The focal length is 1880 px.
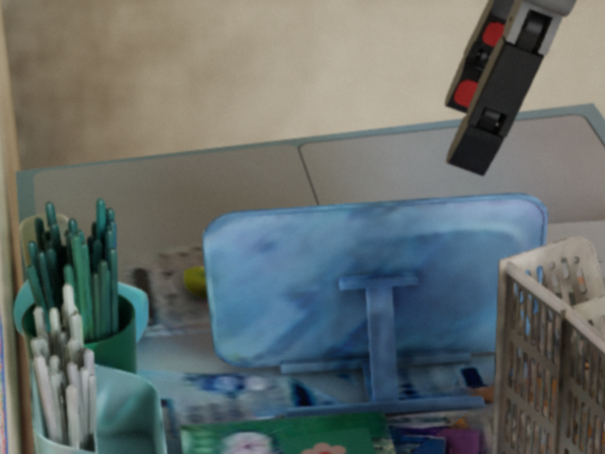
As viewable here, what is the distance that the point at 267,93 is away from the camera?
3192 mm

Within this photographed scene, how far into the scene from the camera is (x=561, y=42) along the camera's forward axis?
323.6 cm

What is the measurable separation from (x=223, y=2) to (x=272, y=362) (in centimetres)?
139.0

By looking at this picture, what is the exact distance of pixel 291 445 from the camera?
166.3 cm

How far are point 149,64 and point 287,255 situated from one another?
1.49 meters

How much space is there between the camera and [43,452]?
1.56 m

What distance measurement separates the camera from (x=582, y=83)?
3.28m

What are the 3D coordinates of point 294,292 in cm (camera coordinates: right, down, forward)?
(-0.7, 6.0, 172.8)

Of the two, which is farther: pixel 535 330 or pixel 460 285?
pixel 460 285

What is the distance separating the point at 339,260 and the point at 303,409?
5.75 inches

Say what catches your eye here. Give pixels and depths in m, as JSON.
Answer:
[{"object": "slotted divider", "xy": [602, 304], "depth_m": 1.400}, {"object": "blue book stand", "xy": [360, 303], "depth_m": 1.748}, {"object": "purple notebook", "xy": [463, 438], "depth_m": 1.674}, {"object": "perforated side panel", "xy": [544, 253], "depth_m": 1.463}, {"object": "slotted plastic rack", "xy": [597, 337], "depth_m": 1.345}]

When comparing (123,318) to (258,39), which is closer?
(123,318)

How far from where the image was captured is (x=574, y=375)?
1393 millimetres

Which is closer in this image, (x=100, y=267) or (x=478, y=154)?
(x=100, y=267)

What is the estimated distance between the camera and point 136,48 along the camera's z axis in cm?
311.4

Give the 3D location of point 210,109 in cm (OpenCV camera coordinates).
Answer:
(-15.6, -20.0, 318.9)

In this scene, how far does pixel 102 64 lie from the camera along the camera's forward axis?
3118 millimetres

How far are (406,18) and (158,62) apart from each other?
0.43 meters
